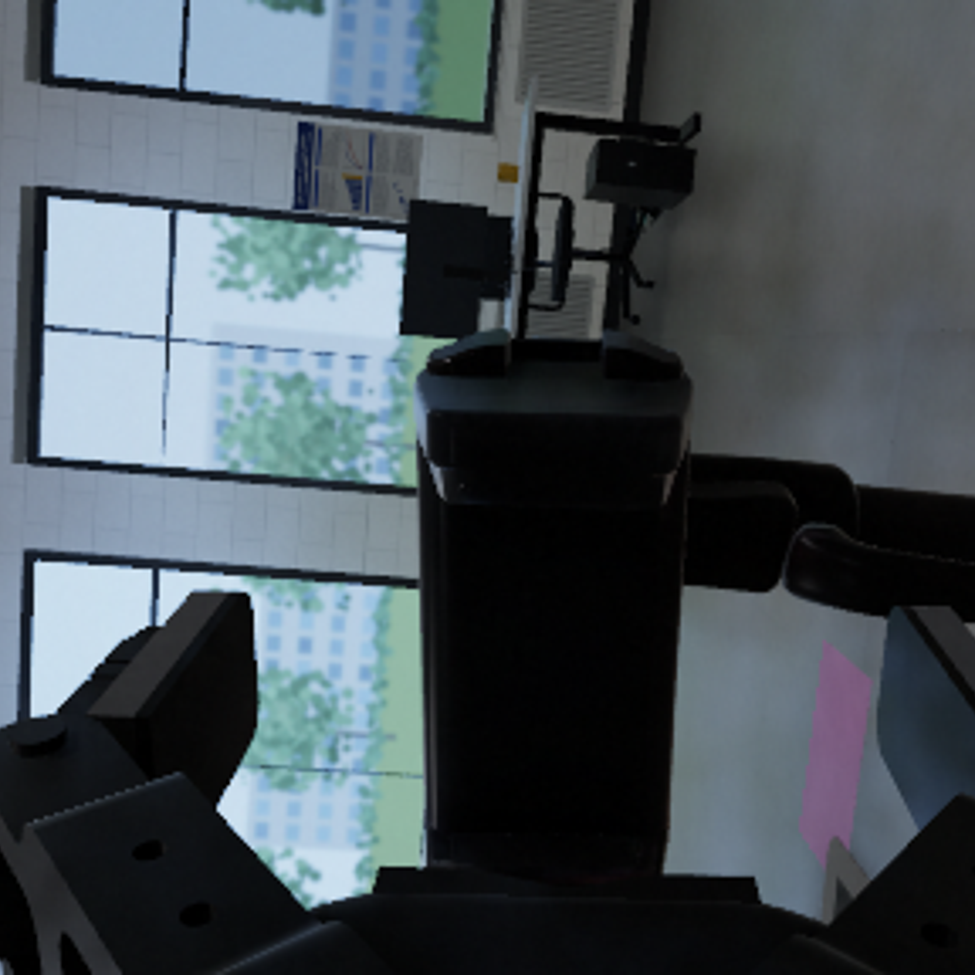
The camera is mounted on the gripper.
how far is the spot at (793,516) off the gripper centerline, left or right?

4.0 cm to the right

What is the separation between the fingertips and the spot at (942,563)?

roughly 7.2 cm

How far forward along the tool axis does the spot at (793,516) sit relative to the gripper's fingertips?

roughly 4.4 cm

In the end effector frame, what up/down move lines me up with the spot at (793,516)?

0.5 cm up

